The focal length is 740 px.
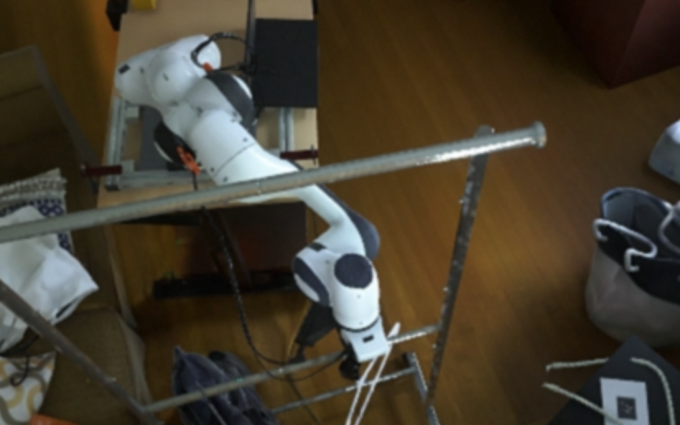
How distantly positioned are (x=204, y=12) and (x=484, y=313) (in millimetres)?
1377

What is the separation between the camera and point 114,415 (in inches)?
78.46

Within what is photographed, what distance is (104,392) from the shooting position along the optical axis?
202.1 cm

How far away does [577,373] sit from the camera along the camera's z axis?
2456mm

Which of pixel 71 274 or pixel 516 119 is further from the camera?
pixel 516 119

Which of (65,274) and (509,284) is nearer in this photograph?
(65,274)

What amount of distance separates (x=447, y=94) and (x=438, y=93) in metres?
0.034

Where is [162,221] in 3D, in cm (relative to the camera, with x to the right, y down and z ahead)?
(-50.1, 2.6, 205.9)

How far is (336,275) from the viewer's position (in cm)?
129.3

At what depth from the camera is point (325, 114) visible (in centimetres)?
304.7

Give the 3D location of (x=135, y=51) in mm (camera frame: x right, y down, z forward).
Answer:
(-642, -505, 2304)

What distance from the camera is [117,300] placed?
2334mm

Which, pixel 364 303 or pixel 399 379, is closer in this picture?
pixel 364 303

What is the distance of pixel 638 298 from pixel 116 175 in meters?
1.598

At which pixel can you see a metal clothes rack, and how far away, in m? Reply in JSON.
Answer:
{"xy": [66, 221], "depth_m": 0.949}

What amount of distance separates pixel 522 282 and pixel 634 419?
753 millimetres

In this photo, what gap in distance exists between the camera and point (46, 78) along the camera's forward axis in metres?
2.498

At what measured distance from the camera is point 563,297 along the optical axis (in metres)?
2.590
